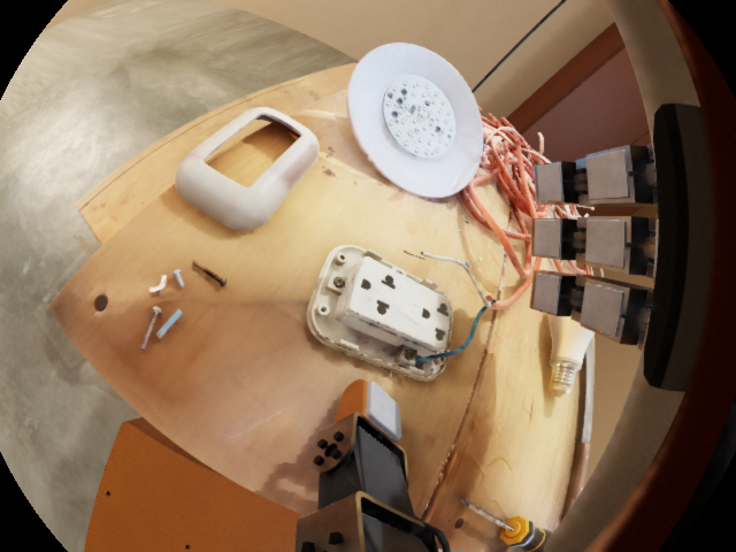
The direct distance between the white socket outlet at (361, 290) and the large knife at (581, 446) works out to 12 inches.
The distance between the lens and the surface at (362, 468) is 3 inches.
The nearer to the camera, of the large knife at (581, 446) and the white outlet cover plate at (216, 201), is the white outlet cover plate.
